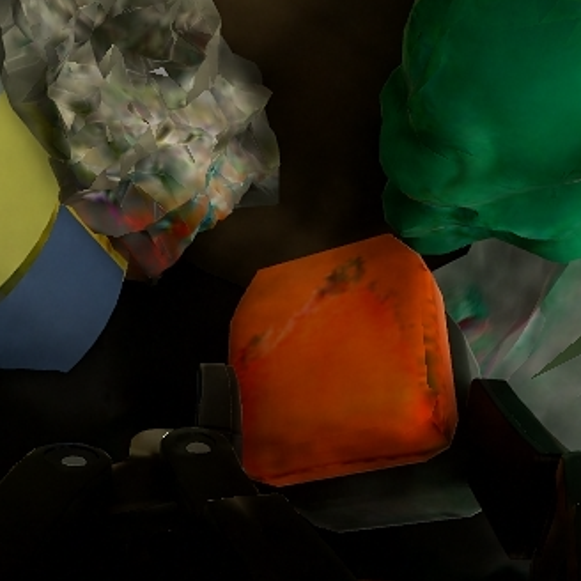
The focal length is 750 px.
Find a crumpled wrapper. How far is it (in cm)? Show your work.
Position in the image: (121, 147)
Edge pixels: (49, 154), (230, 47)
Size in the image = √((230 − 49)² + (154 − 47)²) = 210 px
Real size ≈ 5.0 cm
Distance from the camera = focal length × real size ÷ size in the image = 750 × 5.0 ÷ 210 = 17.9 cm
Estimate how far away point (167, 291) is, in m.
0.21
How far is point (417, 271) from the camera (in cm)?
16.7
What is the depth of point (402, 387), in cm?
15.0
